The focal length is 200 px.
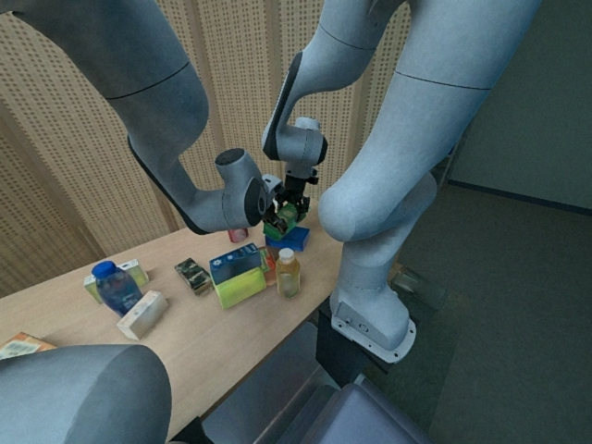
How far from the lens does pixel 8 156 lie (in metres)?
0.95

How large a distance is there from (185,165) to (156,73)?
142.8 centimetres

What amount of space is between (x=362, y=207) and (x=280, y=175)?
116.9cm

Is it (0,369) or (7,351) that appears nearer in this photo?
(0,369)

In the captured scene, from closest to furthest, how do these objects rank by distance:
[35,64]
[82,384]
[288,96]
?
[82,384] → [288,96] → [35,64]

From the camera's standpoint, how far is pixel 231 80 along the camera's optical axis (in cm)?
120.3

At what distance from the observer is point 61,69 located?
97.6cm

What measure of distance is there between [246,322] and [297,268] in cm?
19.8

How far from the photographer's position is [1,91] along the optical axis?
896mm

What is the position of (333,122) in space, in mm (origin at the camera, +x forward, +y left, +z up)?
(1149, -218, 578)

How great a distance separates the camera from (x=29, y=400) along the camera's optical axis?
0.10 metres

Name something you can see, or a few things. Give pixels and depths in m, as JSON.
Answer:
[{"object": "yellow juice bottle", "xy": [285, 276], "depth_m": 0.539}, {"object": "small white box", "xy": [150, 311], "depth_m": 0.516}, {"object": "yellow green box", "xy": [240, 285], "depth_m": 0.558}, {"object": "dark blue bottle", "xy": [115, 289], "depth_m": 0.492}, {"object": "black snack packet", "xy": [191, 271], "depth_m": 0.658}]

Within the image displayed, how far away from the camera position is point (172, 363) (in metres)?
0.45

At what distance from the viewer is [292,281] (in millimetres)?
559

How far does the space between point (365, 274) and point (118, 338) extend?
0.63m

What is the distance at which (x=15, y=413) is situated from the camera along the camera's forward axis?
93 mm

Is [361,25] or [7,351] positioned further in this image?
[7,351]

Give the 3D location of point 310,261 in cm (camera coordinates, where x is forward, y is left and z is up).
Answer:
(72.5, -5.3, -14.4)
